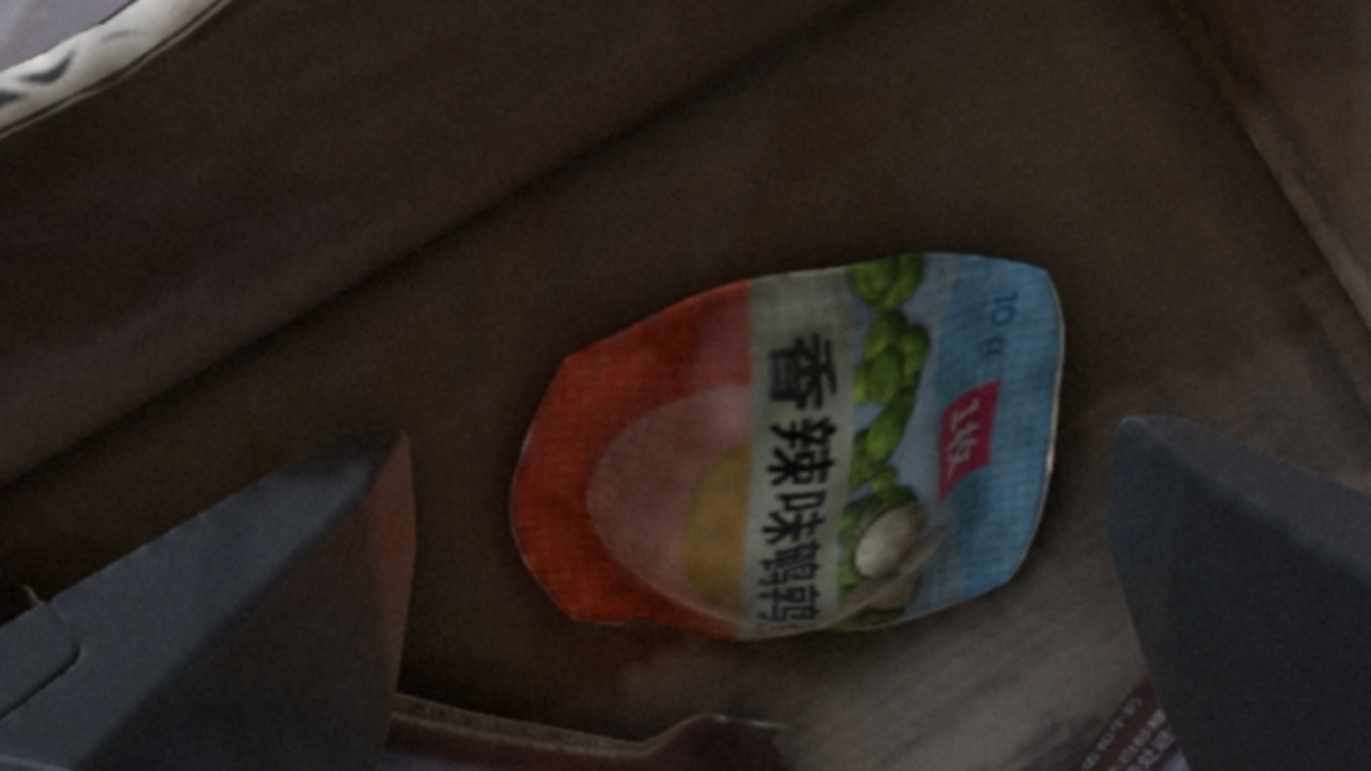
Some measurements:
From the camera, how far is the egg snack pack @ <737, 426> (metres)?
About 0.118 metres.
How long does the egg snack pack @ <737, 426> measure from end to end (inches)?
Best guess, 1.9 inches.
